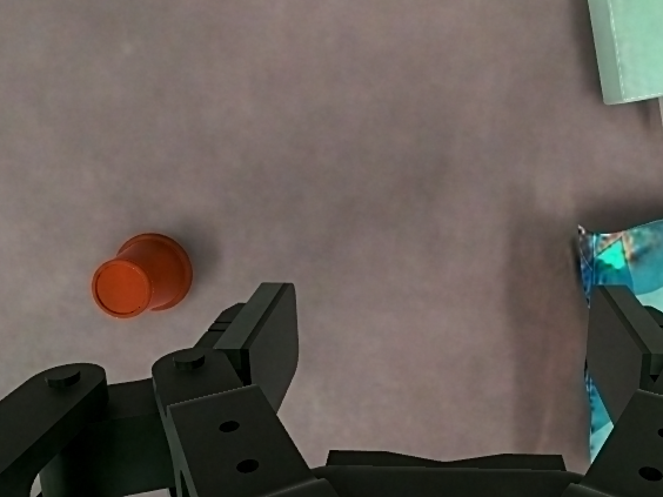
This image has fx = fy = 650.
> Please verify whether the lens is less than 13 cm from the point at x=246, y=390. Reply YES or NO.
YES
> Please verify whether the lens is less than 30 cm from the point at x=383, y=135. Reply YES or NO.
YES
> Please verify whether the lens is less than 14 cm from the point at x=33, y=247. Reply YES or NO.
NO
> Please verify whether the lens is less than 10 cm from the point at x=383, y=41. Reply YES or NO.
NO
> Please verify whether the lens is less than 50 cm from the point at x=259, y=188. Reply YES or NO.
YES
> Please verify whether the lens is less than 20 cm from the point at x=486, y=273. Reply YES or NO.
NO
